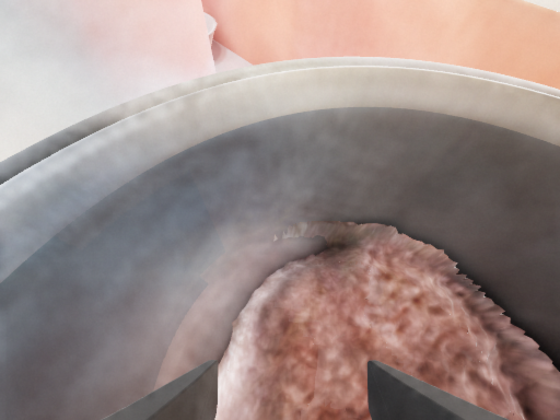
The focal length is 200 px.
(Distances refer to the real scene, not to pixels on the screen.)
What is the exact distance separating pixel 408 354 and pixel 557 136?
11.6 cm

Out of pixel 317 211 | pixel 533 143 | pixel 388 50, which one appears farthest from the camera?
pixel 388 50

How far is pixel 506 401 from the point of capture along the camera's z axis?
0.10 metres

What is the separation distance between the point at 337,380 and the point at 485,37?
321 mm

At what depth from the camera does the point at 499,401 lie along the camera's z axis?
101 mm

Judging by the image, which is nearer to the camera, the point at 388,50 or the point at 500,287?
the point at 500,287

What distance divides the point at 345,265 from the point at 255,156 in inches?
4.00

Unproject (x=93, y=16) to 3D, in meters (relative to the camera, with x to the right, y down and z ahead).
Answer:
(-0.070, -0.072, 0.077)

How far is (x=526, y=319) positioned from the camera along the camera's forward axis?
11.2cm

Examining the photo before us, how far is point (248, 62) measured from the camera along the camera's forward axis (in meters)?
0.45

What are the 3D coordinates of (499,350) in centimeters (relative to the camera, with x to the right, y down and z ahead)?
(12.4, 8.0, 11.6)

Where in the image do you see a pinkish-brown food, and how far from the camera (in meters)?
[505, 354], 0.116 meters

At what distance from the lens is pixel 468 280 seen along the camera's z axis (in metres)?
0.12

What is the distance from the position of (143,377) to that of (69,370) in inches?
2.13

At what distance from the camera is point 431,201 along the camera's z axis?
0.369ft

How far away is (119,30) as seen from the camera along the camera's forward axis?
86mm

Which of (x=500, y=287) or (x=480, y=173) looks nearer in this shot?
(x=480, y=173)

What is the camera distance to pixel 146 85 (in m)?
0.11
